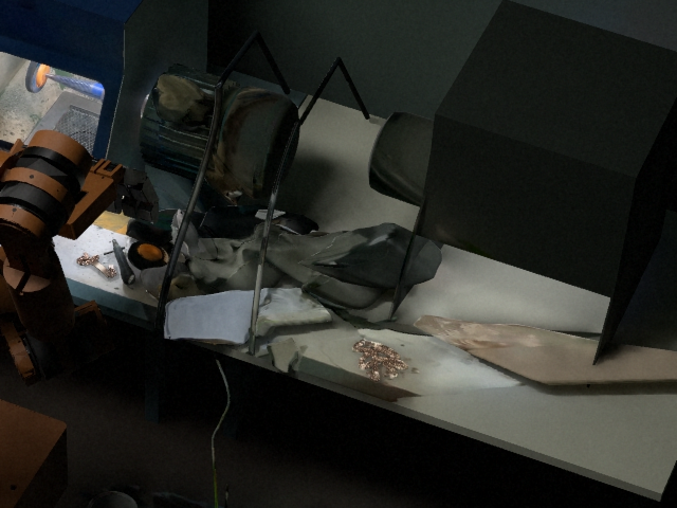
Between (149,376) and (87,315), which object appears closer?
(87,315)

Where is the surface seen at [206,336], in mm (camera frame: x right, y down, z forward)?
(-226, 140, 4451)

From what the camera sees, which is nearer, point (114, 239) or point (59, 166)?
point (59, 166)

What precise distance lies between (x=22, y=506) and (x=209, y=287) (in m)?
0.506

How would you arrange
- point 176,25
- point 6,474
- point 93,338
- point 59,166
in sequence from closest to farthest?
1. point 59,166
2. point 93,338
3. point 6,474
4. point 176,25

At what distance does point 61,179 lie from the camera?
3.602 meters

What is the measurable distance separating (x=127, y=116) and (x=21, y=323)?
2.345ft

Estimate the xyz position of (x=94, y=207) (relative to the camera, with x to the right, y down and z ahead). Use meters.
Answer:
(-0.397, -0.075, 4.229)

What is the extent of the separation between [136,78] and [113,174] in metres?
0.327

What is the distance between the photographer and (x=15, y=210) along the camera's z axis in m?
3.564

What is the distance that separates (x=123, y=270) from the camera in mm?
4546

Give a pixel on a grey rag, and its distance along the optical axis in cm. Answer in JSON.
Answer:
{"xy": [371, 260], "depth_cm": 450.0}

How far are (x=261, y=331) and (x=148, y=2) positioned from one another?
1.965 ft

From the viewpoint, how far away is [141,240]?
461.2cm

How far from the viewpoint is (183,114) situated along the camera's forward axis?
4.481 m

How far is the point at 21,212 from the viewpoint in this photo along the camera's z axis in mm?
3563

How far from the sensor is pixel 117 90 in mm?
4477

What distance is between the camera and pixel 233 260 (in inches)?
178.34
